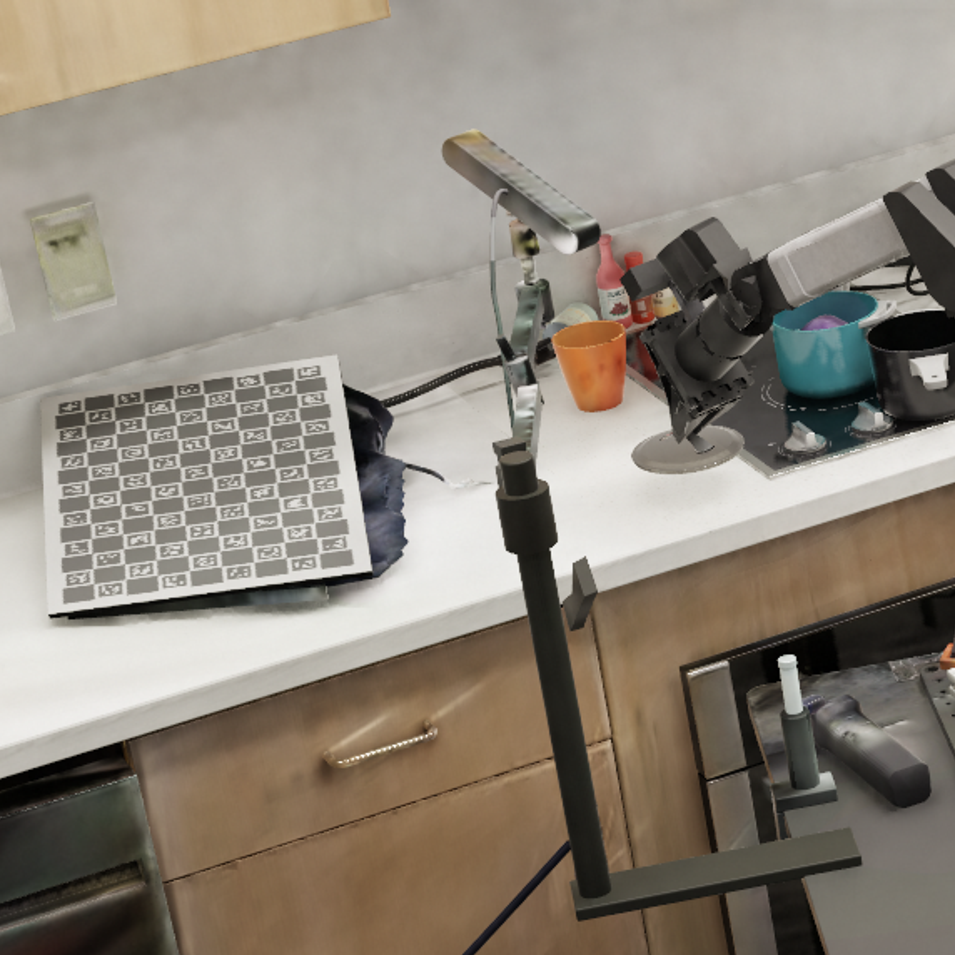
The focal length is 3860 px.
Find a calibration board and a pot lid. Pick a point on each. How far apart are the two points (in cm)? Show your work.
Calibration board: at (157, 501), depth ≈ 383.6 cm
Pot lid: at (695, 448), depth ≈ 377.7 cm
Difference in the image plane ≈ 53.9 cm
Depth difference = 383.6 - 377.7 = 5.9 cm
Total distance = sqrt(difference in the image plane^2 + depth difference^2) = sqrt(53.9^2 + 5.9^2) = 54.2 cm
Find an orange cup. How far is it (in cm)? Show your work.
Pixel: (593, 374)
Opposite edges: (583, 322), (612, 409)
Size in the image = sqrt((612 - 583)^2 + (409 - 322)^2) = 92 px
True size ≈ 10.1 cm
Distance from the camera = focal length * true size / size in the image = 3860 * 10.1 / 92 = 423.8 cm
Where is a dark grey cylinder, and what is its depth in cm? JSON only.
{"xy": [842, 735], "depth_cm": 340.4}
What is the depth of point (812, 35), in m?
4.302
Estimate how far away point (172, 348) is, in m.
4.113
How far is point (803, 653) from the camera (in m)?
3.815
